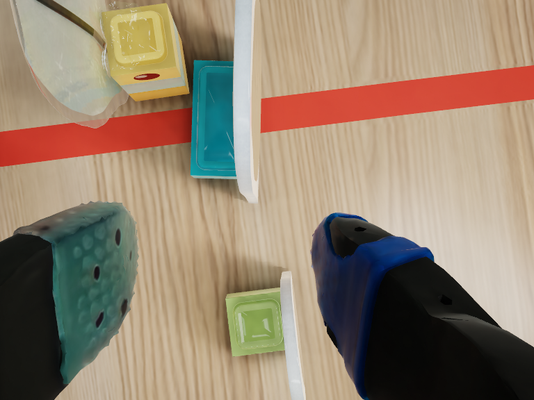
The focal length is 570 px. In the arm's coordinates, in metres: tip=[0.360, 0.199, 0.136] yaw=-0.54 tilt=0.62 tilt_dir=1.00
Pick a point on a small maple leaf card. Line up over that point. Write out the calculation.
Small maple leaf card: at (276, 313)
Spot straight below the gripper: (244, 218)
Gap right in the picture ≈ 0.020 m
Gap up in the picture ≈ -0.050 m
Picture right, in the arm's axes = (cos(yaw), sin(yaw)) = (cos(-0.54), sin(-0.54)) = (0.858, -0.514)
Picture up, in the arm's axes = (-sin(yaw), cos(yaw)) = (0.514, 0.858)
Move = gap right × picture right + gap up × picture up = 0.020 × (0.858, -0.514) + (-0.050) × (0.514, 0.858) = (-0.009, -0.053) m
New position = tip + move = (0.360, 0.199) + (-0.009, -0.053) = (0.351, 0.146) m
Distance to move = √((-0.009)² + (-0.053)²) = 0.054 m
Lined up before the move (within 0.02 m)? 0.054 ≥ 0.02, so no
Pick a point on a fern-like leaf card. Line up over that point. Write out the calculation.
Fern-like leaf card: at (238, 86)
Spot straight below the gripper: (244, 218)
Gap right in the picture ≈ 0.000 m
Gap up in the picture ≈ 0.042 m
Picture right, in the arm's axes = (cos(yaw), sin(yaw)) = (cos(-0.54), sin(-0.54)) = (0.858, -0.514)
Picture up, in the arm's axes = (-sin(yaw), cos(yaw)) = (0.514, 0.858)
Move = gap right × picture right + gap up × picture up = 0.000 × (0.858, -0.514) + 0.042 × (0.514, 0.858) = (0.022, 0.036) m
New position = tip + move = (0.360, 0.199) + (0.022, 0.036) = (0.382, 0.235) m
Distance to move = √(0.022² + 0.036²) = 0.042 m
Lined up before the move (within 0.02 m)? 0.042 ≥ 0.02, so no
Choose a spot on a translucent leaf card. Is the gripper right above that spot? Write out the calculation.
Translucent leaf card: at (122, 62)
Spot straight below the gripper: (244, 218)
Gap right in the picture ≈ -0.059 m
Gap up in the picture ≈ 0.072 m
Picture right, in the arm's axes = (cos(yaw), sin(yaw)) = (cos(-0.54), sin(-0.54)) = (0.858, -0.514)
Picture up, in the arm's axes = (-sin(yaw), cos(yaw)) = (0.514, 0.858)
Move = gap right × picture right + gap up × picture up = -0.059 × (0.858, -0.514) + 0.072 × (0.514, 0.858) = (-0.014, 0.092) m
New position = tip + move = (0.360, 0.199) + (-0.014, 0.092) = (0.346, 0.291) m
Distance to move = √((-0.014)² + 0.092²) = 0.093 m
Lined up (within 0.02 m)? 0.093 ≥ 0.02, so no
